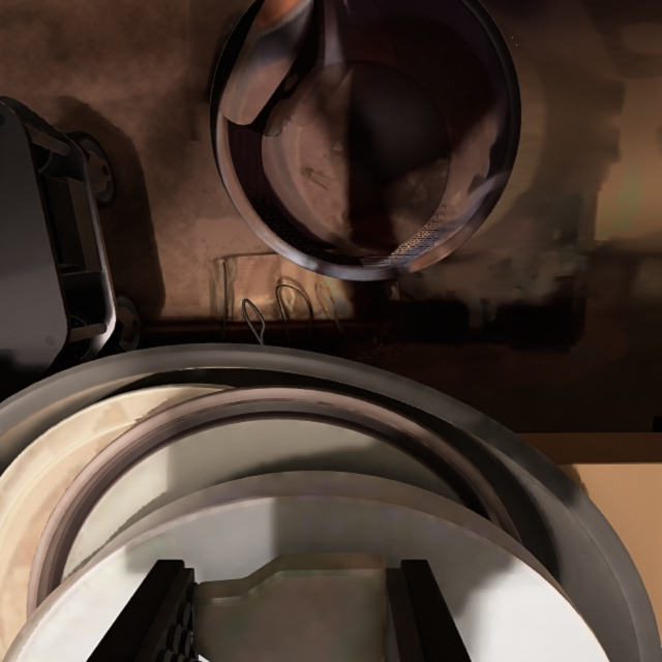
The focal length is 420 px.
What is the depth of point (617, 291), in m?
1.009
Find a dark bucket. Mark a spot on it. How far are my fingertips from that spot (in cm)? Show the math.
Where the fingertips would meet: pixel (292, 624), depth ~ 7.0 cm
Dark bucket: pixel (352, 136), depth ~ 95.5 cm
Forward = object depth - fingertip depth = 95.5 - 7.0 = 88.5 cm
Right of the fingertips ~ 5.5 cm
Down from the fingertips ~ -49.2 cm
Distance = sqrt(forward**2 + right**2 + down**2) = sqrt(88.5**2 + 5.5**2 + (-49.2)**2) = 101.4 cm
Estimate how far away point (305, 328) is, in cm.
101.5
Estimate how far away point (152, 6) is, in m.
0.924
